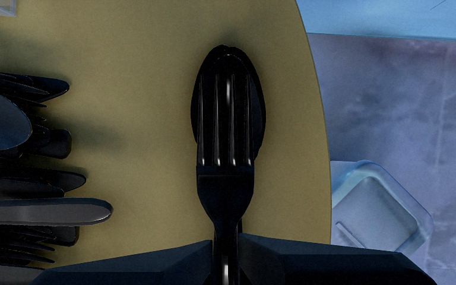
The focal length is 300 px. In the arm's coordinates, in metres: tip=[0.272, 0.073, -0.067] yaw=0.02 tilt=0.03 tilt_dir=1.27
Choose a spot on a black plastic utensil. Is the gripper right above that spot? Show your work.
Black plastic utensil: pixel (59, 145)
Going straight down, the gripper lands at: (225, 246)
Gap right in the picture ≈ -0.074 m
Gap up in the picture ≈ 0.039 m
Picture right, in the arm's axes = (cos(yaw), sin(yaw)) = (cos(0.02), sin(0.02)) = (1.000, 0.020)
Picture up, in the arm's axes = (-sin(yaw), cos(yaw)) = (-0.020, 1.000)
Move = gap right × picture right + gap up × picture up = -0.074 × (1.000, 0.020) + 0.039 × (-0.020, 1.000) = (-0.075, 0.038) m
New position = tip + move = (0.272, 0.073) + (-0.075, 0.038) = (0.197, 0.111) m
Distance to move = √((-0.075)² + 0.038²) = 0.084 m
Lined up (within 0.02 m)? 0.084 ≥ 0.02, so no
